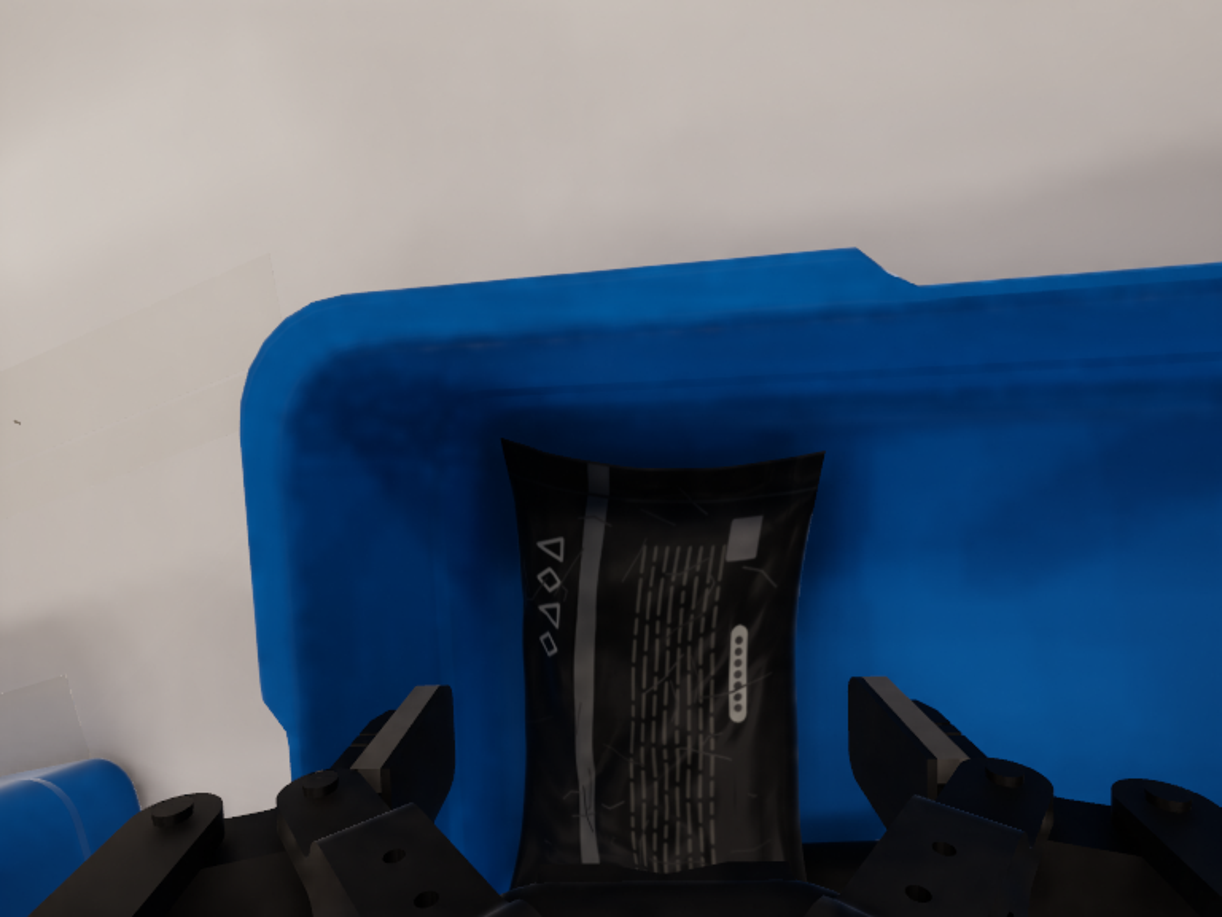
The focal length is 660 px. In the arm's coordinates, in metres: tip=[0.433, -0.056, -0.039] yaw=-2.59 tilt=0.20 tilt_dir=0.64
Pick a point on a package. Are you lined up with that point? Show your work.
Package: at (691, 615)
Going straight down, the gripper lands at: (654, 696)
Error right in the picture: about 0.009 m
Error up in the picture: about 0.019 m
Picture right, in the arm's axes = (cos(yaw), sin(yaw)) = (cos(-2.59), sin(-2.59)) = (-0.852, -0.524)
Picture up, in the arm's axes = (-sin(yaw), cos(yaw)) = (0.524, -0.852)
Move = error right * picture right + error up * picture up = 0.009 * (-0.852, -0.524) + 0.019 * (0.524, -0.852) = (0.002, -0.021) m
Target = tip + move = (0.433, -0.056) + (0.002, -0.021) = (0.435, -0.077) m
Distance to move = sqrt(0.002^2 + (-0.021)^2) = 0.021 m
Lined up (within 0.02 m)? 0.021 >= 0.02, so no
